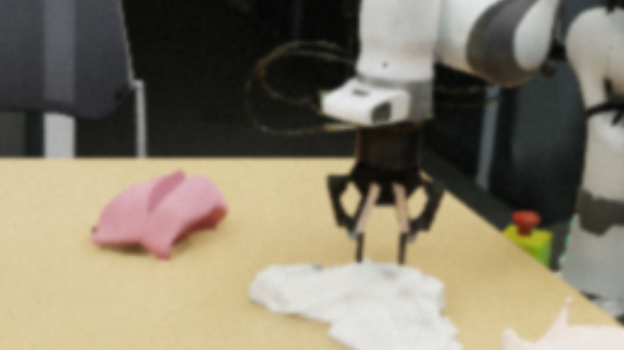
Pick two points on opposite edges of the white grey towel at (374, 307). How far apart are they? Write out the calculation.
Physical size ≈ 24.8 cm
Endpoints: (268, 267), (458, 339)
Apparent size = √((458 − 268)² + (339 − 267)²) = 203 px
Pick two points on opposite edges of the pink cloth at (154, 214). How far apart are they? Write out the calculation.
Physical size ≈ 9.7 cm
Endpoints: (135, 185), (175, 245)
Apparent size = √((175 − 135)² + (245 − 185)²) = 72 px
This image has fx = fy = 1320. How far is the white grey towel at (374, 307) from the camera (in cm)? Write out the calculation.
Distance from the camera = focal length × physical size / apparent size = 1320 × 24.8 / 203 = 161.3 cm
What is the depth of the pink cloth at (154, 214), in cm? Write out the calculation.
Distance from the camera = focal length × physical size / apparent size = 1320 × 9.7 / 72 = 177.8 cm
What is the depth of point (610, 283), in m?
1.881
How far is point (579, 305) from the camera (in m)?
1.719
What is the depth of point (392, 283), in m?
1.591
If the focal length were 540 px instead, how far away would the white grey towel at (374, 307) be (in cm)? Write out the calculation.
Distance from the camera = focal length × physical size / apparent size = 540 × 24.8 / 203 = 66.0 cm
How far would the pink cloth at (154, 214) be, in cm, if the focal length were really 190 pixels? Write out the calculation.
Distance from the camera = focal length × physical size / apparent size = 190 × 9.7 / 72 = 25.6 cm
